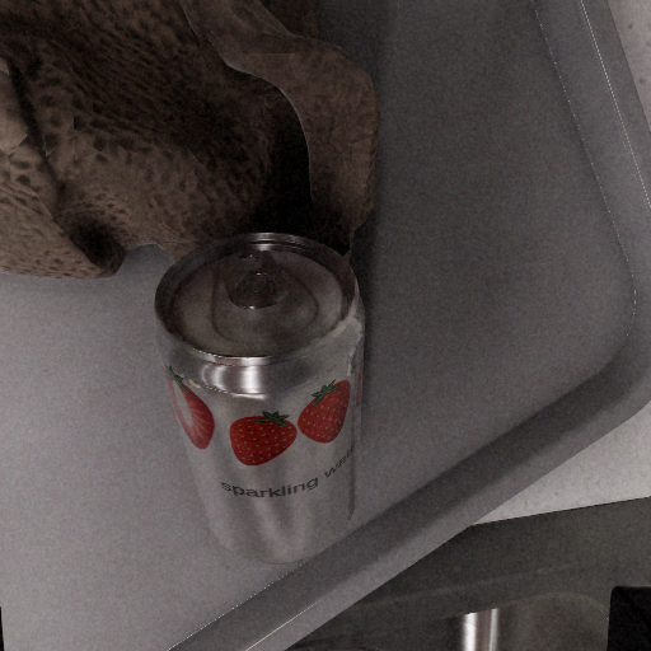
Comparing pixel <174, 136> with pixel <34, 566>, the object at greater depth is pixel <34, 566>.
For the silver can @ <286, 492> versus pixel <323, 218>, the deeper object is pixel <323, 218>.
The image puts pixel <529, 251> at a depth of 9.9 inches.
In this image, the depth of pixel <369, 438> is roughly 9.8 inches.
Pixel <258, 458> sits 6.1 inches from the camera.
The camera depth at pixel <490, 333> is 10.0 inches.
